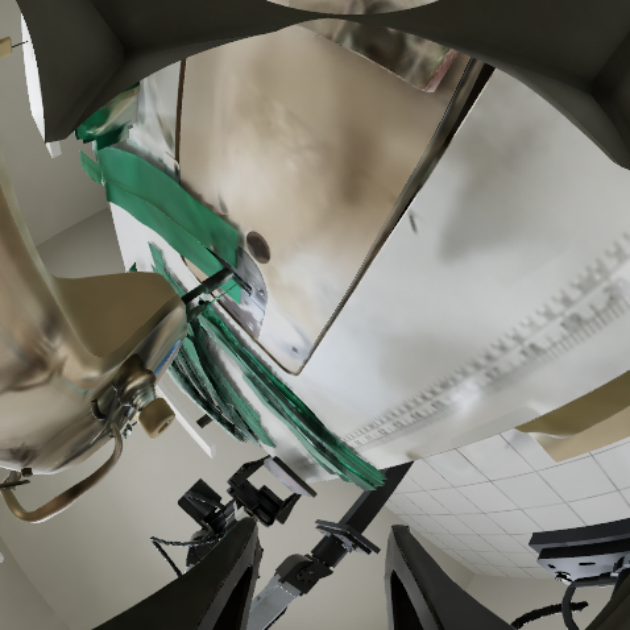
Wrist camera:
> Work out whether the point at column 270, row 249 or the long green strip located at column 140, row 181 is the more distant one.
long green strip located at column 140, row 181
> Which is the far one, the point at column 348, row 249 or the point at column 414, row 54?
point at column 348, row 249
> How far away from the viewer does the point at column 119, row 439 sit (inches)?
6.5
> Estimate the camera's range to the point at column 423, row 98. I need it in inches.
3.8
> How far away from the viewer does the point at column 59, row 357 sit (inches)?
3.8
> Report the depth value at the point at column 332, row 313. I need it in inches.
8.1
